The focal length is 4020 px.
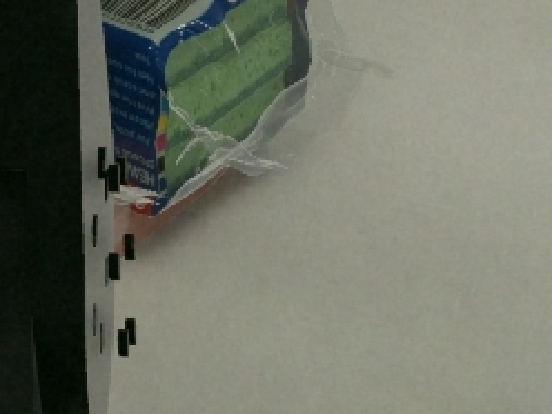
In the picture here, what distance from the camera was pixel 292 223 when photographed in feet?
4.260

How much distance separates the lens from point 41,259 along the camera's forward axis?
25.34 inches

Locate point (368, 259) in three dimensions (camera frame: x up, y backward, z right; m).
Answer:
(-0.017, -1.282, 0.029)

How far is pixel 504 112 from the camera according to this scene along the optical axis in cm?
135.0

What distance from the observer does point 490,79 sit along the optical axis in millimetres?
1366

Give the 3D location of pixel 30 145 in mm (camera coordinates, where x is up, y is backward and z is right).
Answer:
(10, -640, -39)

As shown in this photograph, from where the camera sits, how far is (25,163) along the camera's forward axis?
64.1cm

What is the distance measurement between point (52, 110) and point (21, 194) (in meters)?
0.017

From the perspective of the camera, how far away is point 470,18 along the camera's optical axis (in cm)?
139.7

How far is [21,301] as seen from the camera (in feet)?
2.116

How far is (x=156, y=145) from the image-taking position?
4.113 feet

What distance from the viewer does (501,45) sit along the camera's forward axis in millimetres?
1383

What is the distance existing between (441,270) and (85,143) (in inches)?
25.06

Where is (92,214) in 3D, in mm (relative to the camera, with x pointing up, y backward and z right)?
(-1, -658, -30)
